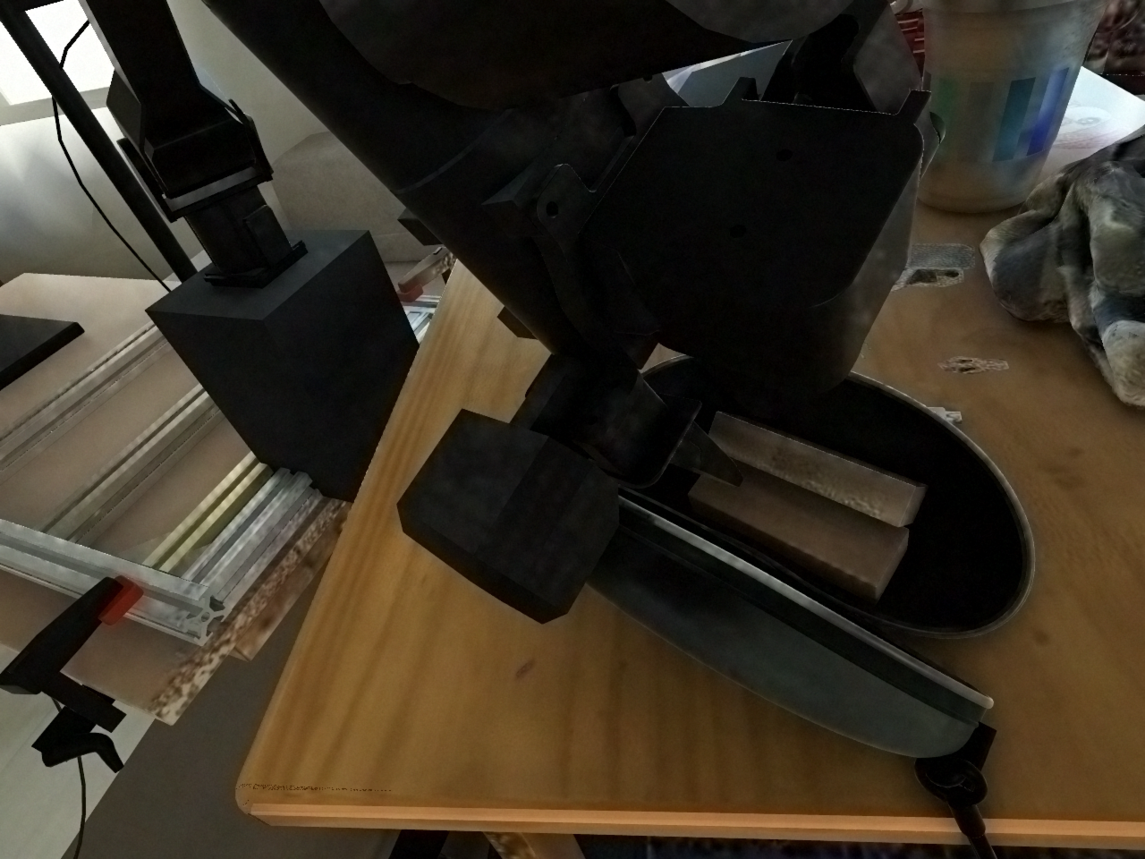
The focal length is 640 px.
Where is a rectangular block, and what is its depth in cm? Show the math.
Location: (828, 464)
Endpoints: (710, 430), (919, 508)
Size in pixels = √((919 − 710)² + (508 − 430)²) = 223 px
Real size ≈ 7.6 cm
Distance = focal length × real size ÷ size in pixels = 640 × 7.6 ÷ 223 = 21.8 cm
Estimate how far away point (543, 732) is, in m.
0.21
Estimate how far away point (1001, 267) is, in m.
0.31
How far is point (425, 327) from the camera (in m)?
0.80
